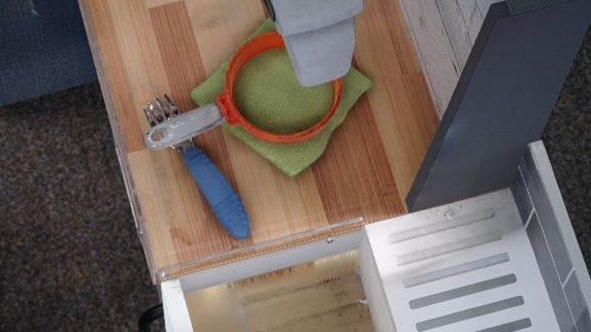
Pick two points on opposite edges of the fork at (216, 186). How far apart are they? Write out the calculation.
Actual size ≈ 2.1 cm
Opposite edges: (204, 194), (227, 180)
Apparent size = sqrt((227 - 204)^2 + (194 - 180)^2) = 27 px
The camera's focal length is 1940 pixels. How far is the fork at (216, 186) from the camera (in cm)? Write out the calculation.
Distance = focal length * actual size / apparent size = 1940 * 2.1 / 27 = 150.9 cm
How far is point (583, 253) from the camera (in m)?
2.037
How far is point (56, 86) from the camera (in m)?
2.081
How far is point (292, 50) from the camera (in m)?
1.369
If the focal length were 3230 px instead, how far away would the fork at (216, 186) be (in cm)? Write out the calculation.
Distance = focal length * actual size / apparent size = 3230 * 2.1 / 27 = 251.2 cm
